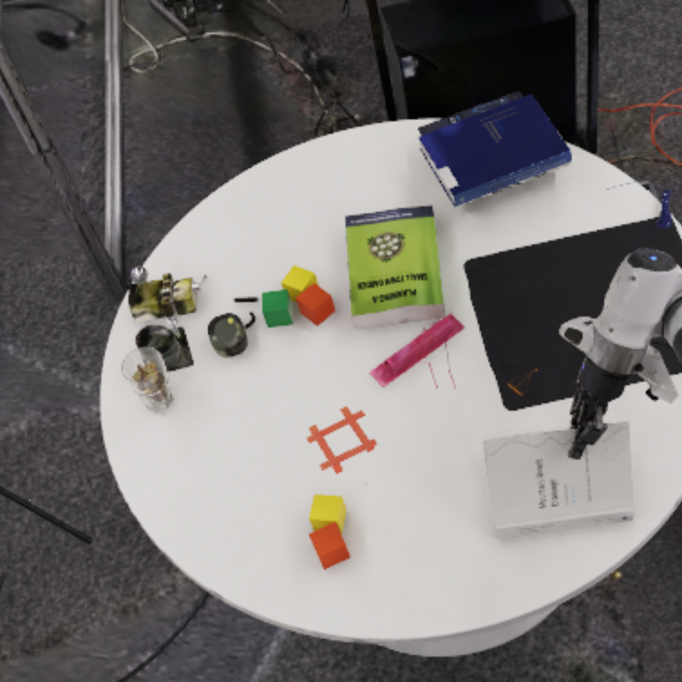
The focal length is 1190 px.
The red cube at (317, 312) sits 2.27 metres from the camera.
From where the picture was taken, the white book at (521, 505) is about 1.97 metres away.
